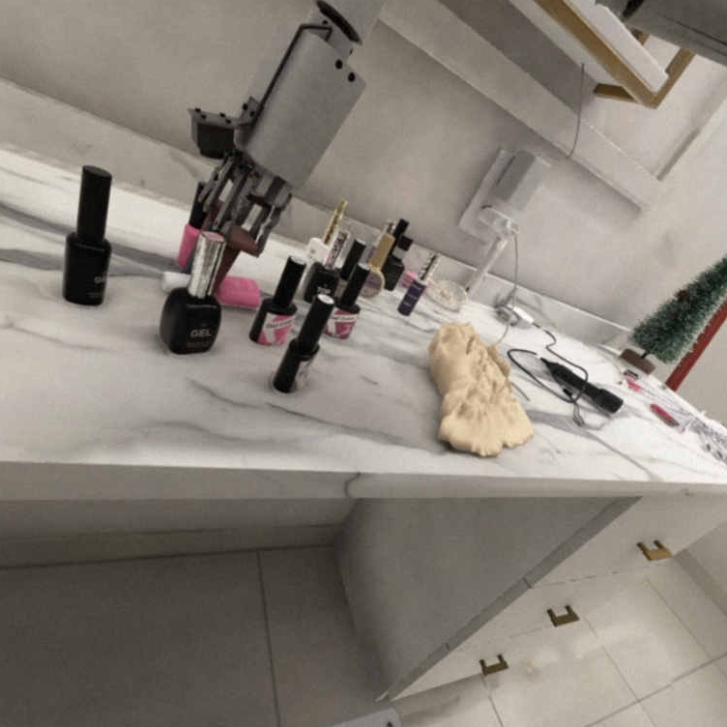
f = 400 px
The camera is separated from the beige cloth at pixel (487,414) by 0.365 meters.
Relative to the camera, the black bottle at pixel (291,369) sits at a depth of 0.284 meters.
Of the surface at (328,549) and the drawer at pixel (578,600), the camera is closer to the drawer at pixel (578,600).
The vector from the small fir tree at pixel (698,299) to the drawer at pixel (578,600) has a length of 0.675 meters.
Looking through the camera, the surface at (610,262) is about 0.852 meters away.
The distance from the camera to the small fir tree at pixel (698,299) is 0.824 meters.
